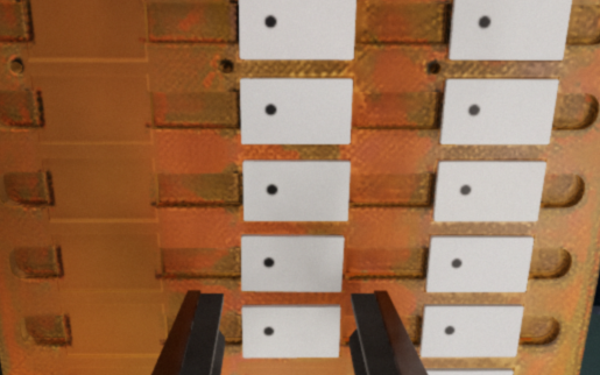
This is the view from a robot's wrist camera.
(1) How far from the spot at pixel (302, 94) is the spot at pixel (195, 169)?
a. 4 cm
b. 9 cm
Solution: a
(2) Please compute the straight-line distance between the spot at pixel (61, 264) and the spot at pixel (446, 198).
a. 3 cm
b. 7 cm
c. 13 cm
Solution: c
(3) Estimate the camera's range to the spot at pixel (61, 264).
a. 12 cm
b. 20 cm
Solution: b
(4) What is the direct line distance between the spot at pixel (559, 183) and the spot at pixel (392, 27)?
a. 16 cm
b. 32 cm
c. 8 cm
Solution: c
(5) Is the spot at pixel (446, 198) less than 25 cm from the camera?
a. No
b. Yes
Solution: b
(6) From the camera's point of view, is the spot at pixel (559, 183) more than 30 cm away?
a. No
b. Yes
Solution: a
